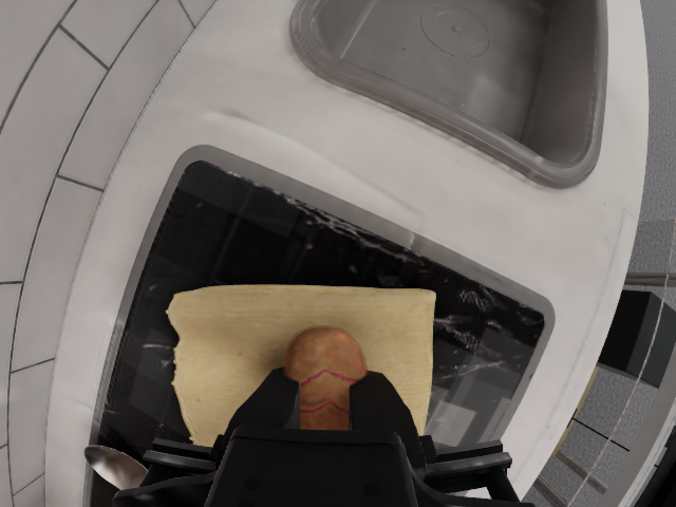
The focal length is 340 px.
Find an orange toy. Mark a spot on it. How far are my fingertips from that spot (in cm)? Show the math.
Where the fingertips would meet: at (327, 392), depth ≈ 11.7 cm
Orange toy: at (313, 364), depth ≈ 10.1 cm
Forward = object depth − fingertip depth = 10.1 − 11.7 = -1.6 cm
Right of the fingertips ≈ -0.4 cm
Down from the fingertips ≈ -1.6 cm
Total distance = √(forward² + right² + down²) = √((-1.6)² + (-0.4)² + (-1.6)²) = 2.3 cm
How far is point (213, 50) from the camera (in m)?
0.145
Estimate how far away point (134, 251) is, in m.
0.141
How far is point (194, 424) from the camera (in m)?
0.128
